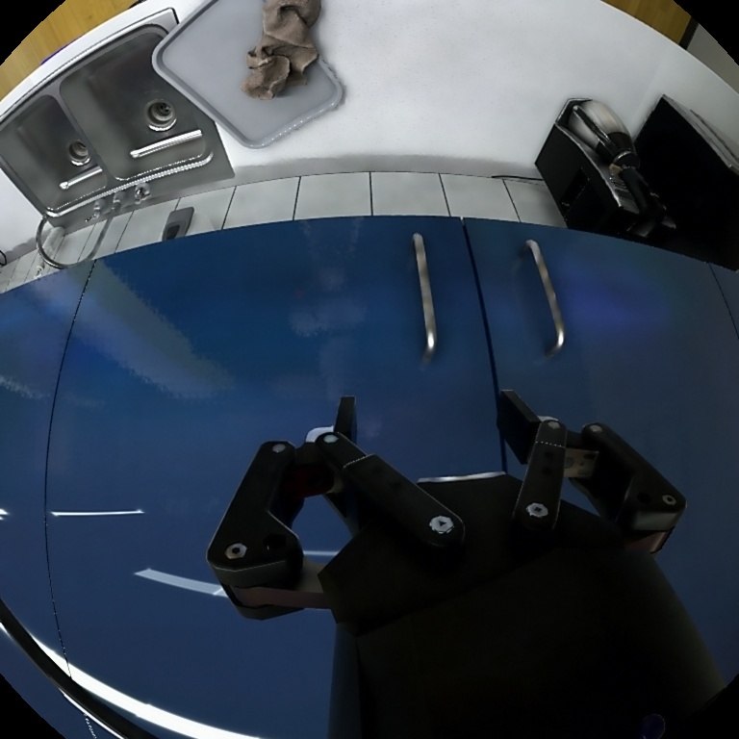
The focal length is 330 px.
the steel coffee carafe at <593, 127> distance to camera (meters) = 0.472
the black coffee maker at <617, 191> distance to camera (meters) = 0.472
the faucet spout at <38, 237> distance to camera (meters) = 0.521
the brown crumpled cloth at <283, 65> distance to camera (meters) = 0.478
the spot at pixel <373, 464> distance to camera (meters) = 0.095
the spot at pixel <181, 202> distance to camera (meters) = 0.826
